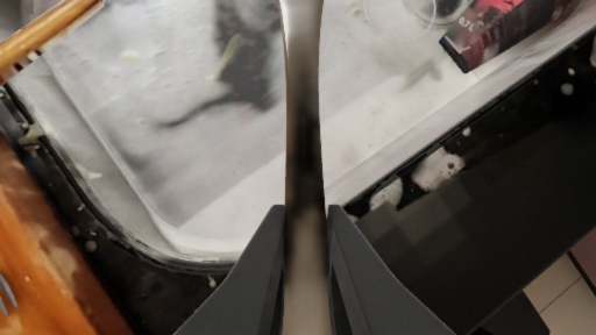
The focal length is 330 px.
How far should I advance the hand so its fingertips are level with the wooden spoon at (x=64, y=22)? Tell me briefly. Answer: Estimated 120 mm.
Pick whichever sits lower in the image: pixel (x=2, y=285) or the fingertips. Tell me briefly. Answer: In the image, pixel (x=2, y=285) appears lower than the fingertips.
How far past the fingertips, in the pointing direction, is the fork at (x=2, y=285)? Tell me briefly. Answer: About 32 mm.
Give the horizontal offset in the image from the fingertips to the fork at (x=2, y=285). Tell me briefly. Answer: 148 mm to the left or so.
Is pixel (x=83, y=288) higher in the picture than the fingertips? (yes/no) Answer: No.
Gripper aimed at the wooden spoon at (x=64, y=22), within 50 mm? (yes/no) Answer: no
